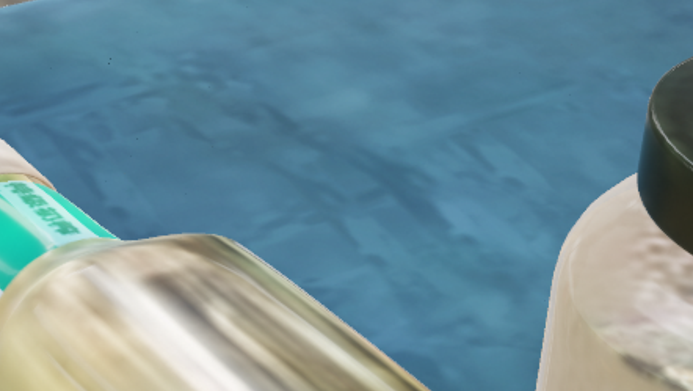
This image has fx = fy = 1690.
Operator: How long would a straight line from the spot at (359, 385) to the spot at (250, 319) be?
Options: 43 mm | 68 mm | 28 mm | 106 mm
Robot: 28 mm
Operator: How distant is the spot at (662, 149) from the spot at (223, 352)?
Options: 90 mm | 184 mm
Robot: 90 mm
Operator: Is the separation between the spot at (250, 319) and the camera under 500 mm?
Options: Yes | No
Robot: Yes
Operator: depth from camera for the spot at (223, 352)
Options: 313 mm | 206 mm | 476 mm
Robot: 313 mm
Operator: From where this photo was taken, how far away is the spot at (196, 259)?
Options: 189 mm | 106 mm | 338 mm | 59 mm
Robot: 338 mm
